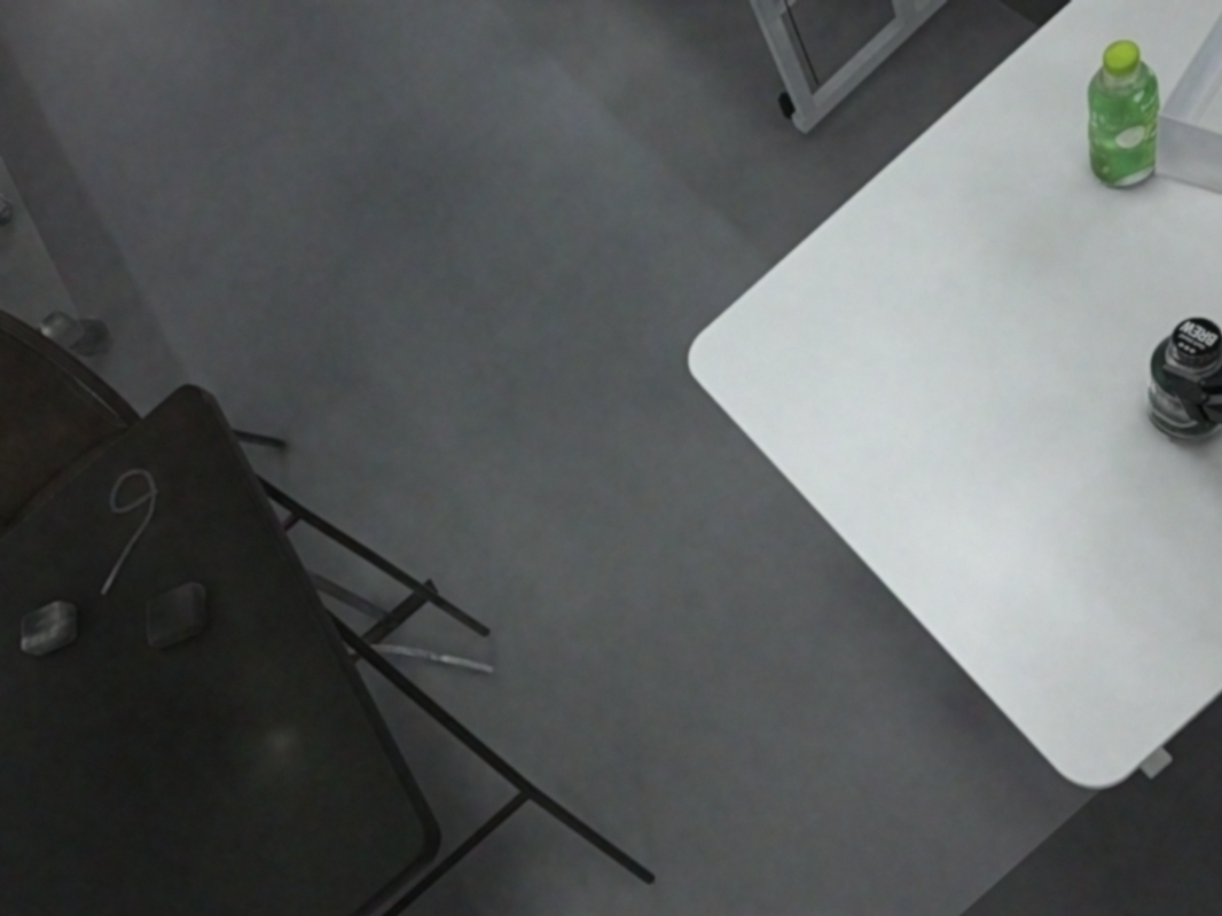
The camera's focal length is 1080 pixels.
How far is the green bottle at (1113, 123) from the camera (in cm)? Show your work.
True size ≈ 5.9 cm
Endpoints: (1088, 124), (1156, 122)
Size in pixels = √((1156 − 1088)² + (124 − 122)²) = 68 px
Distance = focal length × true size / size in pixels = 1080 × 5.9 / 68 = 93.7 cm
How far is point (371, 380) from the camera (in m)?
2.34
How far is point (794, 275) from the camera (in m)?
1.14
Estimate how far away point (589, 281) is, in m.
2.24
